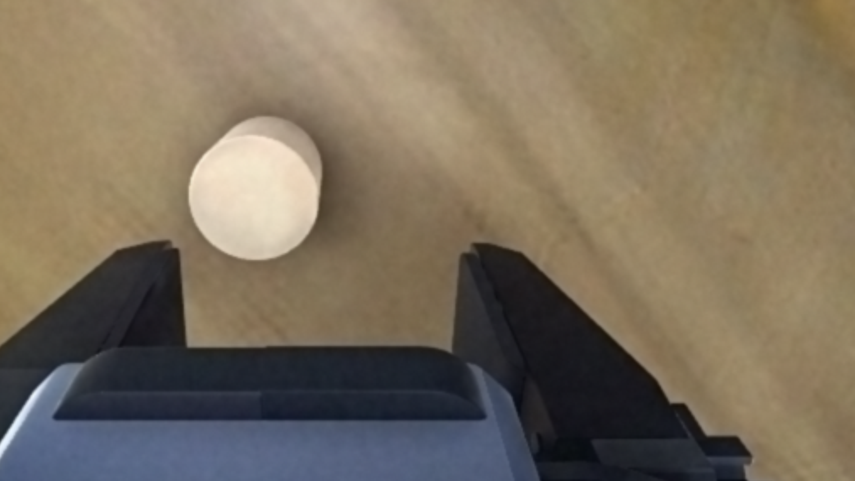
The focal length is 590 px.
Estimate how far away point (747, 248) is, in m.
0.172
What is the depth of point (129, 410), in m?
0.030
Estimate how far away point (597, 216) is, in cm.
16.9
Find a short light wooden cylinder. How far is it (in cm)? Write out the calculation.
Position in the image: (253, 205)
Endpoints: (215, 145), (306, 236)
Span in pixels = √((306 - 215)² + (236 - 145)²) = 129 px
Actual span ≈ 2.9 cm
Depth = focal length × actual span / span in pixels = 590 × 2.9 / 129 = 13.3 cm
